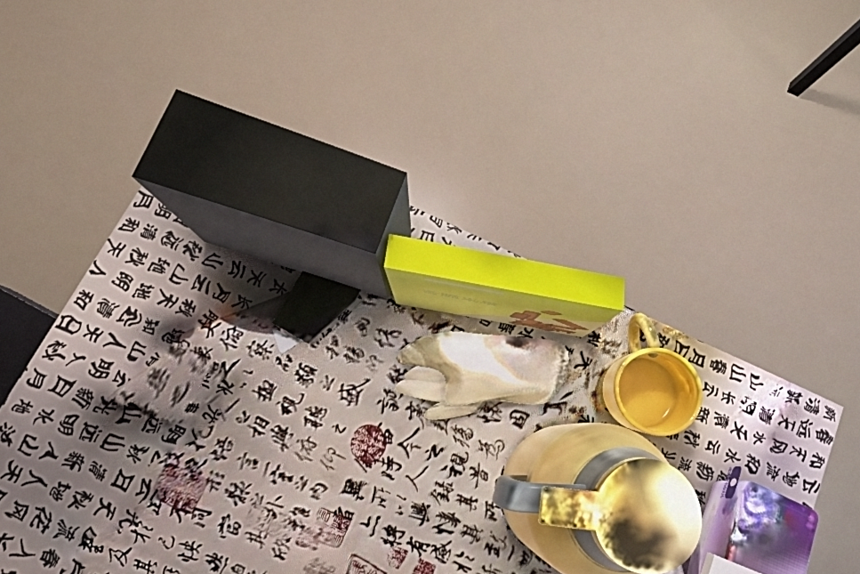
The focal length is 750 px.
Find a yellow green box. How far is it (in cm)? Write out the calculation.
Position in the image: (470, 270)
Edges: (384, 267), (622, 310)
Size in the image = sqrt((622 - 384)**2 + (310 - 267)**2) = 242 px
Physical size ~ 21.6 cm
Distance from the camera = focal length * physical size / size in the image = 750 * 21.6 / 242 = 66.9 cm
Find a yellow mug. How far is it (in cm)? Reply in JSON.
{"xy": [652, 377], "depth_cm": 86.7}
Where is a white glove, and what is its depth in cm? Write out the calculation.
Position in the image: (462, 375)
Edges: (397, 382), (568, 356)
Size in the image = sqrt((568 - 397)**2 + (382 - 356)**2) = 173 px
Physical size ~ 18.8 cm
Distance from the camera = focal length * physical size / size in the image = 750 * 18.8 / 173 = 81.5 cm
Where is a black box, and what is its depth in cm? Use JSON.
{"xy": [354, 213], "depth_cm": 64.1}
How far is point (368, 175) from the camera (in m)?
0.651
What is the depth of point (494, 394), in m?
0.815
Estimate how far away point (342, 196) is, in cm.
64.3
